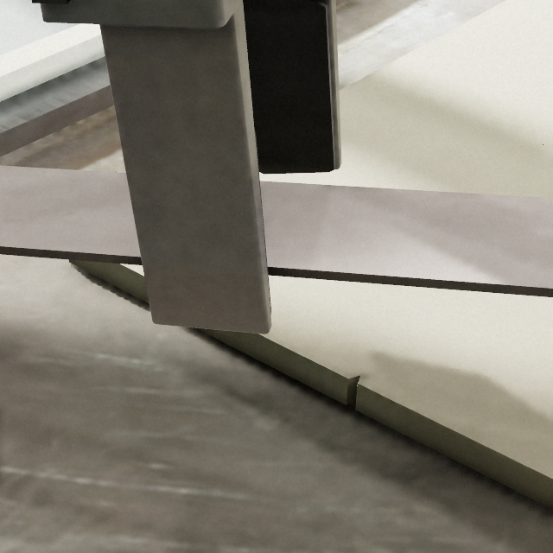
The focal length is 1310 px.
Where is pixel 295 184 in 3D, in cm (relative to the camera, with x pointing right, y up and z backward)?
(0.5, 2.6, -37.0)

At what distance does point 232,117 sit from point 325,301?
4.99 inches

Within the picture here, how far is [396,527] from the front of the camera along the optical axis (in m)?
0.336

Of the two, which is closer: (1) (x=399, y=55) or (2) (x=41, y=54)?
(2) (x=41, y=54)

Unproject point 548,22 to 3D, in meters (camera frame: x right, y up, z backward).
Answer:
(0.120, 0.112, -0.578)

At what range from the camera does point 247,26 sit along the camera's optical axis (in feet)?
1.193

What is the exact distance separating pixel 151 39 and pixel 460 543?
0.489 ft

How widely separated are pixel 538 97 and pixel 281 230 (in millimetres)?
207

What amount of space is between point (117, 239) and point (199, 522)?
77mm

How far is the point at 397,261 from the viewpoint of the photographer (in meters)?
0.329

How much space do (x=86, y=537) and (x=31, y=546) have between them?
0.045 ft

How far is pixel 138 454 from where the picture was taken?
1.170 ft

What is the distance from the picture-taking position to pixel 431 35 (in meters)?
0.588

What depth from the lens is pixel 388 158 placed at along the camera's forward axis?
474mm

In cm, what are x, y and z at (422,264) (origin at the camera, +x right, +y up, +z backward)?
(3.6, 0.3, -32.7)

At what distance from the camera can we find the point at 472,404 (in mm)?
362

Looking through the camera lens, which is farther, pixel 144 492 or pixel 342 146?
pixel 342 146

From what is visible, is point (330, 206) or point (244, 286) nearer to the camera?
point (244, 286)

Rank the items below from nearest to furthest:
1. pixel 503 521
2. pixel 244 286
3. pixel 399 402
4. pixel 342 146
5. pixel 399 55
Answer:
pixel 244 286
pixel 503 521
pixel 399 402
pixel 342 146
pixel 399 55

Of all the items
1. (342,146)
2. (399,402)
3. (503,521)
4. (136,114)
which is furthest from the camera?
(342,146)

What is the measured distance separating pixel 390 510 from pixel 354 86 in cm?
22.5

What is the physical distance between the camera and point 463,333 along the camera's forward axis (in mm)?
389

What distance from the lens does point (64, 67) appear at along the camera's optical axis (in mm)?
497
